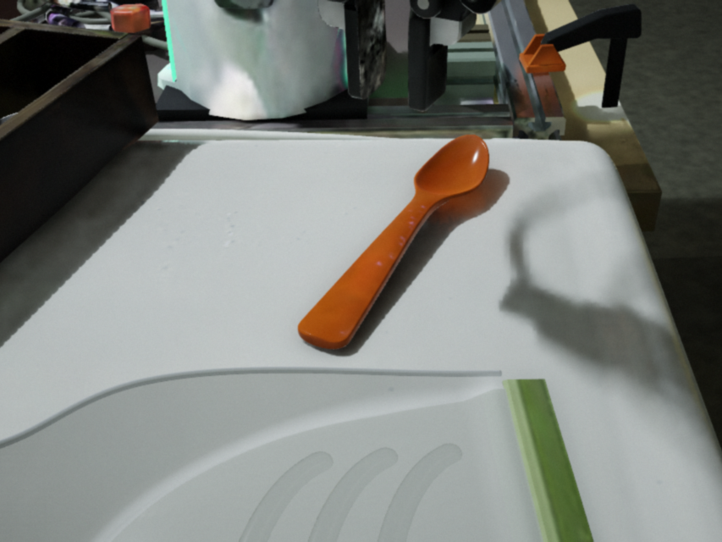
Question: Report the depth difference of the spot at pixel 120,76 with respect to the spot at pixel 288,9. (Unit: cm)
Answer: Roughly -19.0 cm.

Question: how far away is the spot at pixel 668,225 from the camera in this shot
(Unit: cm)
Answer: Roughly 203.2 cm.

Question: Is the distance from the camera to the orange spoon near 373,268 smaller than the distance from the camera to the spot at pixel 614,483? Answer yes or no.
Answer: No.

